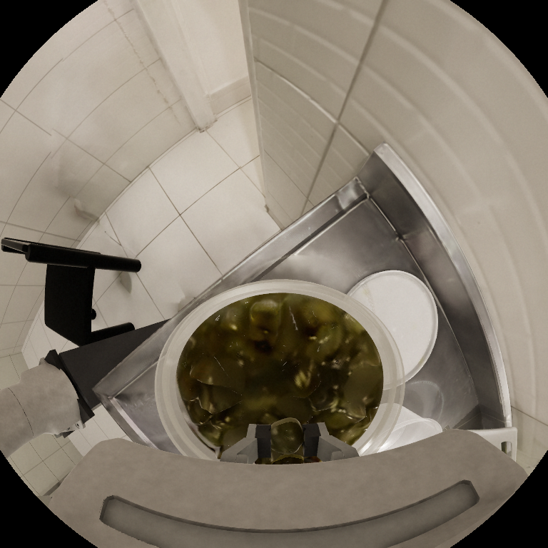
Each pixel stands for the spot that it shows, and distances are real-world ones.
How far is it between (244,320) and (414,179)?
0.819 ft

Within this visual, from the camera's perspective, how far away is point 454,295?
257mm

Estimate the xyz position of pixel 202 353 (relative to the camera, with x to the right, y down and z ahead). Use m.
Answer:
(-0.057, 0.063, 0.163)

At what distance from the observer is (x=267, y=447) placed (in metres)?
0.11

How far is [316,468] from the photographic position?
0.233 ft

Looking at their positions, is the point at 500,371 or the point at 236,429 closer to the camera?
the point at 236,429

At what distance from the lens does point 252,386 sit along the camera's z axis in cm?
16.2

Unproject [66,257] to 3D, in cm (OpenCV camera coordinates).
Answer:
(-87.9, -7.1, 66.2)

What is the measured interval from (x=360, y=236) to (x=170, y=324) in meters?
0.31

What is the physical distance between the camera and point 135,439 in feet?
0.95

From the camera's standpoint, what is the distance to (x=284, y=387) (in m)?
0.16

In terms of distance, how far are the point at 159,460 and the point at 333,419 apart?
145mm

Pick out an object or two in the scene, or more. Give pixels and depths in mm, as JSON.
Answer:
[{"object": "pickle slice", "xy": [287, 430], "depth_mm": 114}]

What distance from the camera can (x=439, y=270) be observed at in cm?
26.2

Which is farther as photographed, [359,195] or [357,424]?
[359,195]

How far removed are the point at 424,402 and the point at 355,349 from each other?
0.31 metres

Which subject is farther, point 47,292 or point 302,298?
point 47,292

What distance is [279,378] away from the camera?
0.533ft
